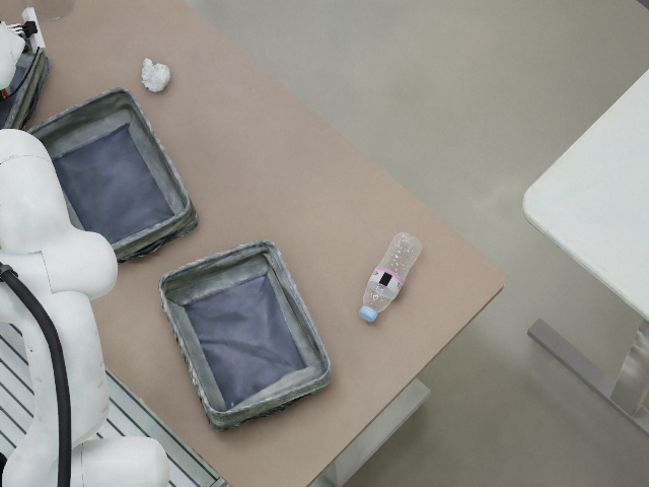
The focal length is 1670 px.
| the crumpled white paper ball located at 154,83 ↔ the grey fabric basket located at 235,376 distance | 0.6 metres. |
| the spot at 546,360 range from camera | 3.8 metres. |
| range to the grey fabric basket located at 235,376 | 2.9 metres. |
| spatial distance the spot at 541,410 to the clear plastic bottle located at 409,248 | 1.0 metres. |
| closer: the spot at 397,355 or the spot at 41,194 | The spot at 41,194. |
